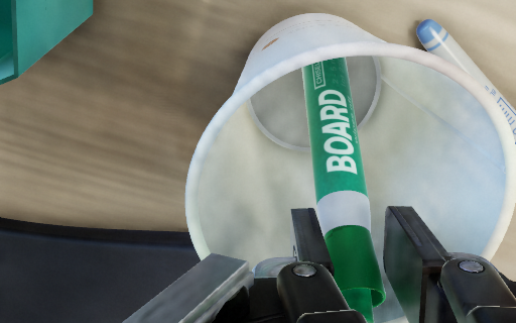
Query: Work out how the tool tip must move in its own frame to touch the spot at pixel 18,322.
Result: left: 5.4 in, then down: 3.2 in, then forward: 3.3 in
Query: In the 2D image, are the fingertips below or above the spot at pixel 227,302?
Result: above
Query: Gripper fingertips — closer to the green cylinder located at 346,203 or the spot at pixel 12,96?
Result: the green cylinder located at 346,203
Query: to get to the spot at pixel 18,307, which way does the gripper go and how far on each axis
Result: left: 5.4 in, then down: 2.9 in, then forward: 3.3 in
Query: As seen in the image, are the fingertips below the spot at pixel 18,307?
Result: no
